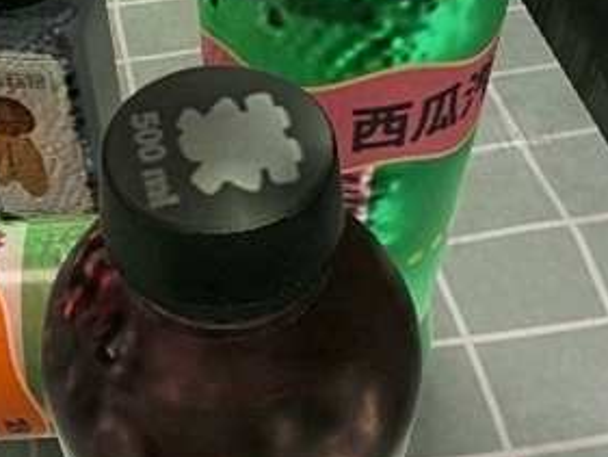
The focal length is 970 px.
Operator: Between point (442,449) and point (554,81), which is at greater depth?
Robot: point (554,81)
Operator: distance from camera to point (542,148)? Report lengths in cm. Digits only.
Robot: 37.7
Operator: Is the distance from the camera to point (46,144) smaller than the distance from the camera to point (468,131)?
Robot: No
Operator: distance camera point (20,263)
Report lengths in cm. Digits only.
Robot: 25.6
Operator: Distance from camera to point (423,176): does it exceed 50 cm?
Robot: No
